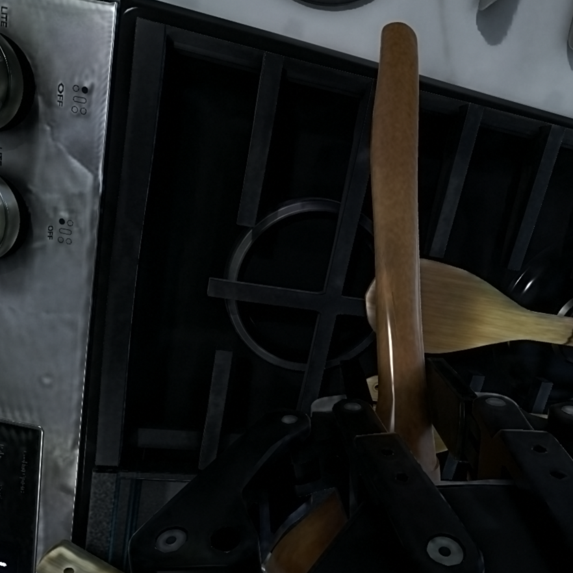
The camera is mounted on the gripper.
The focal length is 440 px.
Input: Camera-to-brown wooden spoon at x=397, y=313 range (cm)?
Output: The depth is 16 cm.
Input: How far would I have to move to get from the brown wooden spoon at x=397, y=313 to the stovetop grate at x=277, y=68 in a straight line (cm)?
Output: Roughly 15 cm.
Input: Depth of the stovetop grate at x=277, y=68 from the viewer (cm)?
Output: Depth: 23 cm.
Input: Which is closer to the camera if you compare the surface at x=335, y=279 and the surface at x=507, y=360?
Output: Going with the surface at x=335, y=279.
